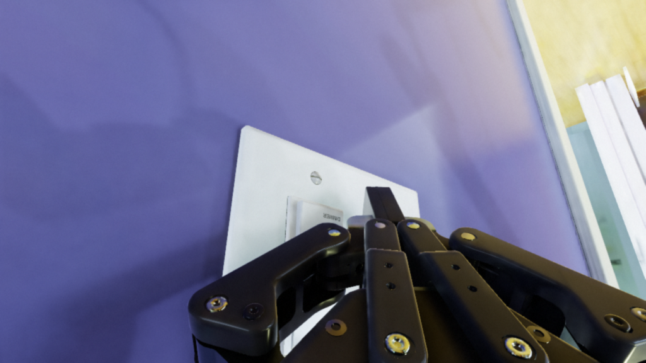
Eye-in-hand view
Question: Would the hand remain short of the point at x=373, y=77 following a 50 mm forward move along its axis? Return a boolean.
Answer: true

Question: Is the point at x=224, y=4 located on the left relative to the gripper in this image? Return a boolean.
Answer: true

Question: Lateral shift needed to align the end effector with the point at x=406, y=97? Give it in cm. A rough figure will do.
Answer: 4 to the right

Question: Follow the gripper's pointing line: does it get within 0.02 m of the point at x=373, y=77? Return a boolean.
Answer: false

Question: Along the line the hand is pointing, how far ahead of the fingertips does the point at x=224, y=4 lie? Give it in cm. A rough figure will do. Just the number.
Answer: 4

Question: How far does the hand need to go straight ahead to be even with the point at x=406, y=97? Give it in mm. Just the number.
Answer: 118

